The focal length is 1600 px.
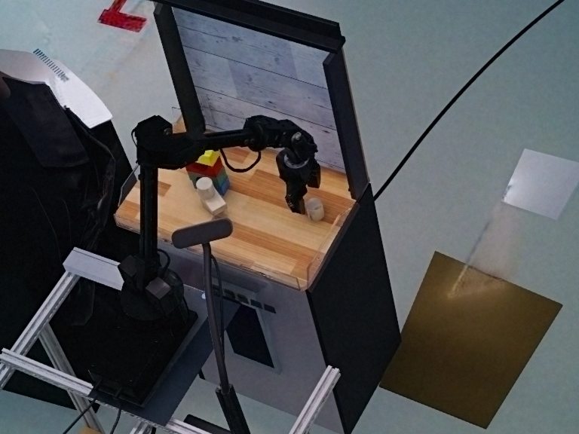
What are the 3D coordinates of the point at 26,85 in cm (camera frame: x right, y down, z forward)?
(-51.3, -25.6, 310.8)

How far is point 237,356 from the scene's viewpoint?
3.04m

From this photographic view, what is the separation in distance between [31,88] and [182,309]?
2.369ft

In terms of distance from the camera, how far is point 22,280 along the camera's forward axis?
2.86m

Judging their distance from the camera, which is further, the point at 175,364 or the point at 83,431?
the point at 83,431

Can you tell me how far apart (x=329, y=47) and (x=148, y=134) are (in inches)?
12.96

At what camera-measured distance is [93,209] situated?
2992 millimetres

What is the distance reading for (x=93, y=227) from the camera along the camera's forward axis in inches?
117.91

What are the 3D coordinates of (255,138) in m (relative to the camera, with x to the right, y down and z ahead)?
(-0.053, -0.125, 2.533)

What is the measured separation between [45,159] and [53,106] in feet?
0.45

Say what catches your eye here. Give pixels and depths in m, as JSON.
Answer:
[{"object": "wooden cylinder", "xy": [316, 203], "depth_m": 2.750}, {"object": "flat wooden block", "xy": [212, 205], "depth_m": 2.765}]

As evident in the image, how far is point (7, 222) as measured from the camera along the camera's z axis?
9.655ft

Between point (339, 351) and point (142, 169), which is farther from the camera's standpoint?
point (339, 351)

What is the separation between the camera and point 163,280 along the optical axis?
2.53 m

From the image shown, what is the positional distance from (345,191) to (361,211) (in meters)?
0.05

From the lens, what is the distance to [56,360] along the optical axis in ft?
9.28

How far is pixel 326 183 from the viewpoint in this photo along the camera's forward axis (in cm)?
281.1

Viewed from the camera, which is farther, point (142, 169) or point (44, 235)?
point (44, 235)
